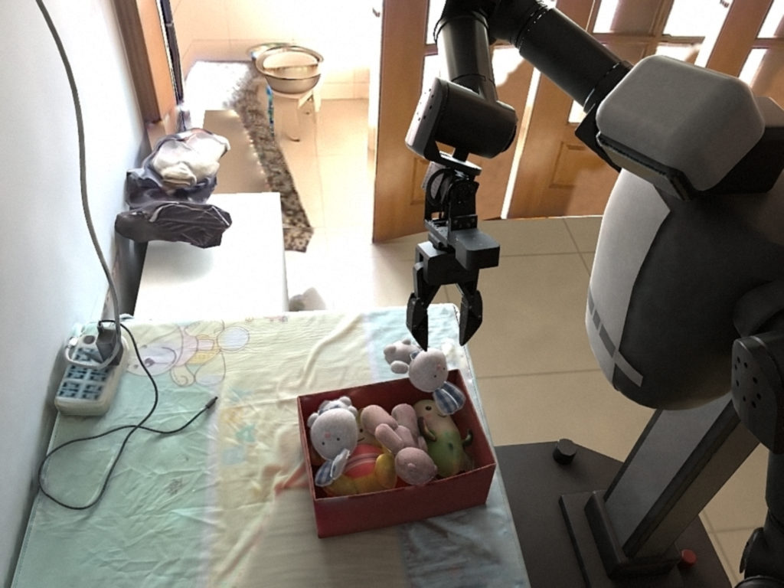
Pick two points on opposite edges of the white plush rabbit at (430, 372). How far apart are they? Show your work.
Real size ≈ 15.8 cm
Opposite edges: (392, 341), (465, 401)
Apparent size = √((465 - 392)² + (401 - 341)²) = 94 px
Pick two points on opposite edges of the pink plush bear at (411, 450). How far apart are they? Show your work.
Real size ≈ 14.4 cm
Opposite edges: (380, 406), (431, 478)
Apparent size = √((431 - 380)² + (478 - 406)²) = 88 px
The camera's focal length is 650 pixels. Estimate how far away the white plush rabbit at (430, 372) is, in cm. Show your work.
Distance from the camera = focal length × real size / apparent size = 650 × 15.8 / 94 = 109.3 cm
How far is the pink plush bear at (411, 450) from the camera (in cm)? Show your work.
Distance from the camera = focal length × real size / apparent size = 650 × 14.4 / 88 = 106.4 cm
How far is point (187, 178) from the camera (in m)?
1.805
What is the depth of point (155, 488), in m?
1.085
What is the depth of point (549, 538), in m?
1.547
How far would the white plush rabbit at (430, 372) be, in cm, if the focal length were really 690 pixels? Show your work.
Distance from the camera = focal length × real size / apparent size = 690 × 15.8 / 94 = 116.0 cm
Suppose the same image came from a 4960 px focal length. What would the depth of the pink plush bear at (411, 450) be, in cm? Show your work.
Distance from the camera = focal length × real size / apparent size = 4960 × 14.4 / 88 = 811.6 cm
